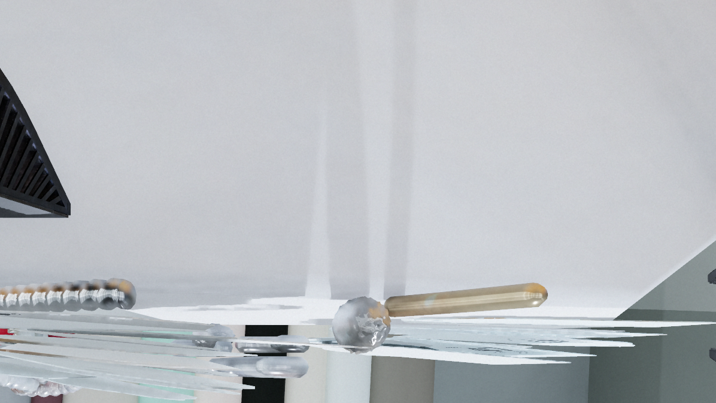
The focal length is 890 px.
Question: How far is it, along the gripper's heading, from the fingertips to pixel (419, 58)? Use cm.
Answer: About 8 cm

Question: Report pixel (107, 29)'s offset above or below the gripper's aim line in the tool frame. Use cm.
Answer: 8 cm up

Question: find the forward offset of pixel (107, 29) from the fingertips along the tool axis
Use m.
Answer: About 0.04 m

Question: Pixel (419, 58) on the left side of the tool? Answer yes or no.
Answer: No

